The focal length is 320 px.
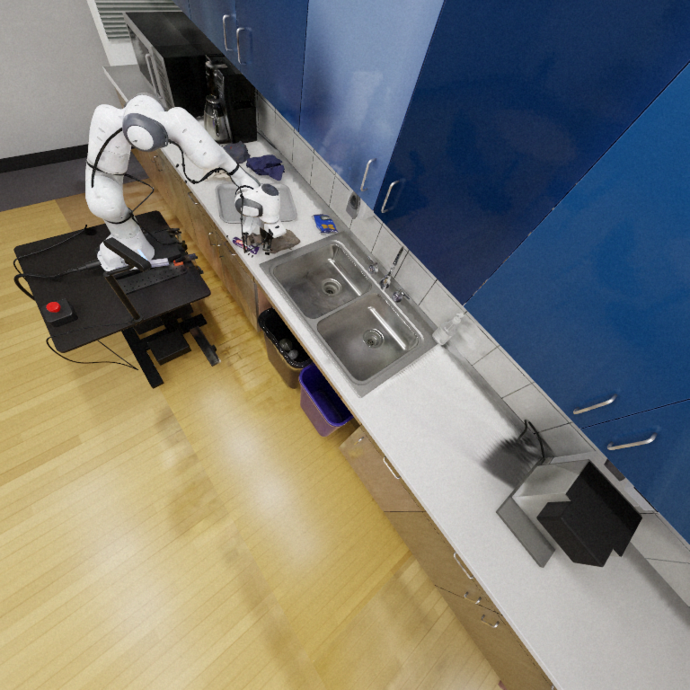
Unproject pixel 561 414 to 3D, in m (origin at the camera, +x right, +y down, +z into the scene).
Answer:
(0.881, 0.283, 1.284)

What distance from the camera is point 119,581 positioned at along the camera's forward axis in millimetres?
1564

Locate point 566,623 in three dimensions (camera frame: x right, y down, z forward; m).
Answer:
(0.789, 0.993, 1.126)

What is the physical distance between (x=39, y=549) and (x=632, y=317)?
251.3 cm

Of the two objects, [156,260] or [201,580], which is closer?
[156,260]

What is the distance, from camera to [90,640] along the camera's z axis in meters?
1.452

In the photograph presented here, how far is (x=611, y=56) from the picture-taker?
0.491 m

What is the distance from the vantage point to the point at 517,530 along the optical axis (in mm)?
1218

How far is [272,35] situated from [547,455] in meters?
1.949

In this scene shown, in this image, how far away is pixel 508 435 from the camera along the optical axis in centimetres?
142.5

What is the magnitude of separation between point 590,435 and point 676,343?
0.328 metres

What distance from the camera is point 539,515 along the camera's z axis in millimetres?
1092

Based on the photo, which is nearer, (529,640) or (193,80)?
(529,640)

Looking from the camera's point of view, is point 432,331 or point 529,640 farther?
point 432,331

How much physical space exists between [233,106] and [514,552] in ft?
8.381

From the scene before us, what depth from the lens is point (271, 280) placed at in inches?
60.94

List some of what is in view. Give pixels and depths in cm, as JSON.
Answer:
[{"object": "black grey box", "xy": [550, 512], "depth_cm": 106.3}, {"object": "cupboard door", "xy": [271, 57], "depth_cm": 111.3}, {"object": "low door", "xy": [476, 617], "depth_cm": 146.3}]

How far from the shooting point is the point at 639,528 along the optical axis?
1.248 metres
